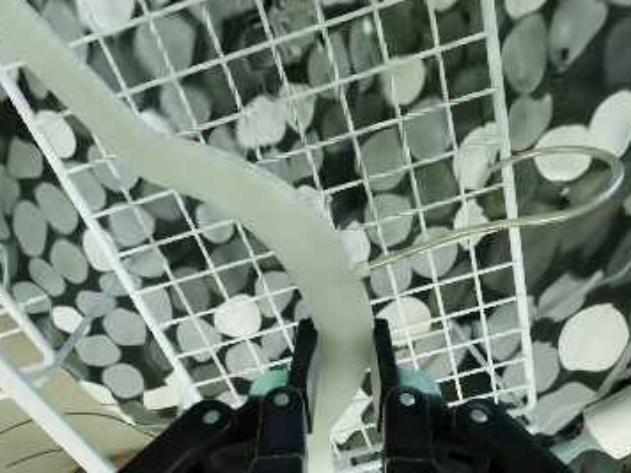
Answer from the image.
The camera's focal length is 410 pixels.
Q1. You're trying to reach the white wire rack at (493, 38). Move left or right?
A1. right

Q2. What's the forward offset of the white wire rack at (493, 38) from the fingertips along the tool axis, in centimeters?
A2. 11.5cm

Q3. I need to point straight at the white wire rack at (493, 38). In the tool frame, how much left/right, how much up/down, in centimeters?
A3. right: 7.7cm / up: 10.3cm

